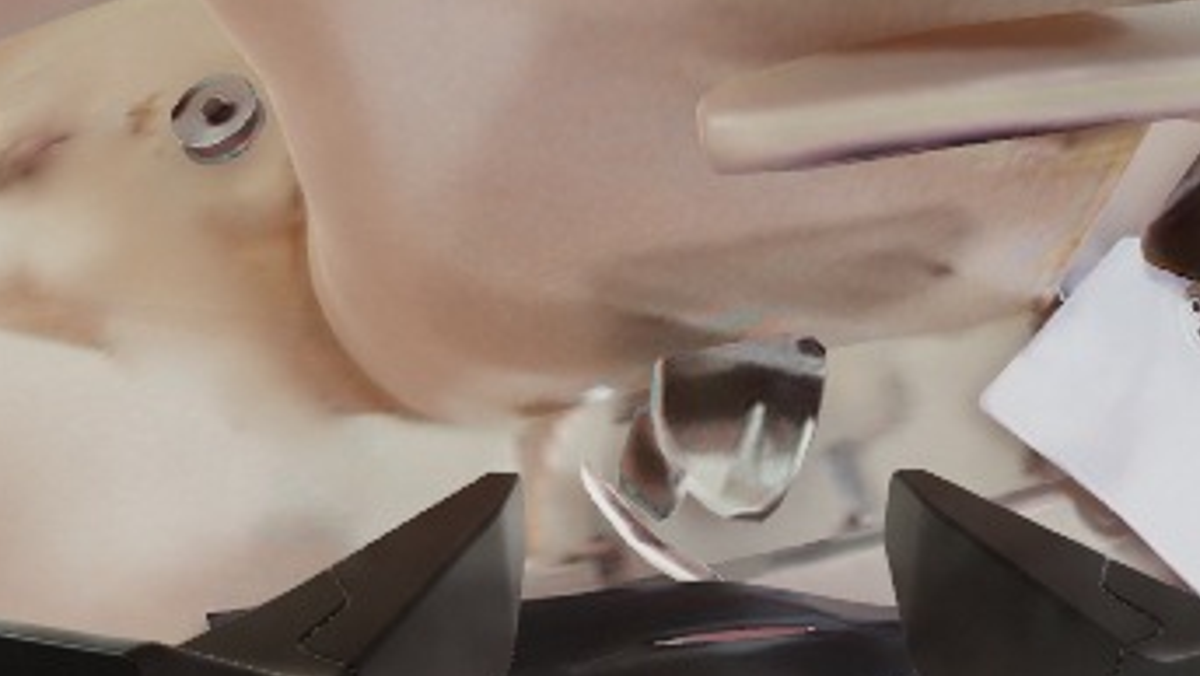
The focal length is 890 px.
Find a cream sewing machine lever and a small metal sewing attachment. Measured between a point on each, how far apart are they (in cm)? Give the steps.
Cream sewing machine lever: pixel (893, 106), depth ≈ 7.3 cm
Small metal sewing attachment: pixel (764, 404), depth ≈ 14.6 cm
Offset across the image ≈ 2.9 cm
Depth offset = 14.6 - 7.3 = 7.3 cm
Total distance = √(offset across the image² + depth offset²) = √(2.9² + 7.3²) = 7.9 cm
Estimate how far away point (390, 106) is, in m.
0.09
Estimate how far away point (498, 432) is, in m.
0.15
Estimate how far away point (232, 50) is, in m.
0.19
